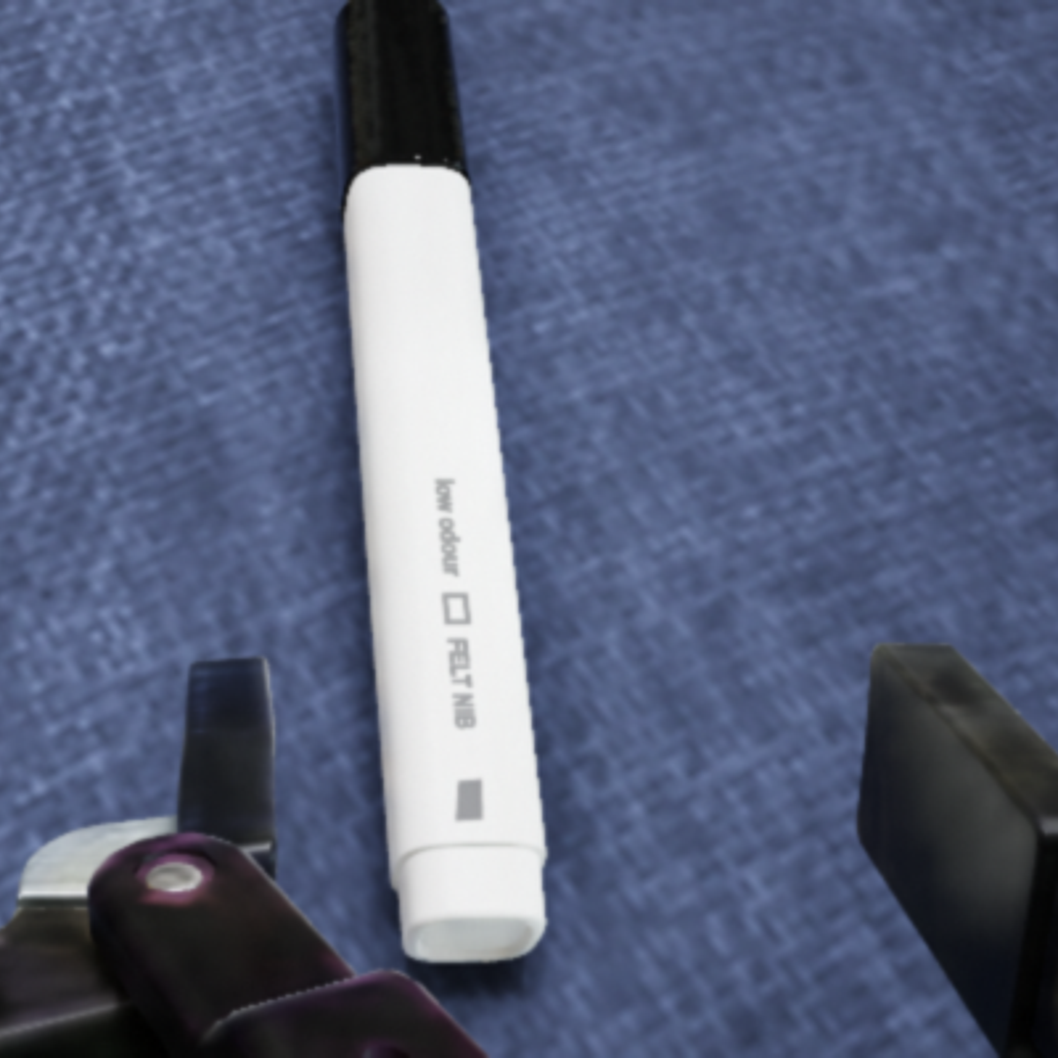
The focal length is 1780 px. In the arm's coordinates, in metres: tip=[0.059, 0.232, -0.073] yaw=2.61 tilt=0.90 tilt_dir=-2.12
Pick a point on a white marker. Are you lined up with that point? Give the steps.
White marker: at (458, 874)
Spot straight below the gripper: (527, 821)
Gap right in the image ≈ -0.007 m
Gap up in the image ≈ -0.005 m
Image right, in the arm's axes = (cos(yaw), sin(yaw)) = (cos(2.61), sin(2.61)) = (-0.862, 0.507)
Image up, in the arm's axes = (-sin(yaw), cos(yaw)) = (-0.507, -0.862)
Move = gap right × image right + gap up × image up = -0.007 × (-0.862, 0.507) + (-0.005) × (-0.507, -0.862) = (0.009, 0.001) m
Target = tip + move = (0.059, 0.232) + (0.009, 0.001) = (0.068, 0.233) m
Distance to move = √(0.009² + 0.001²) = 0.009 m
Lined up (within 0.02 m)? 0.009 < 0.02, so yes
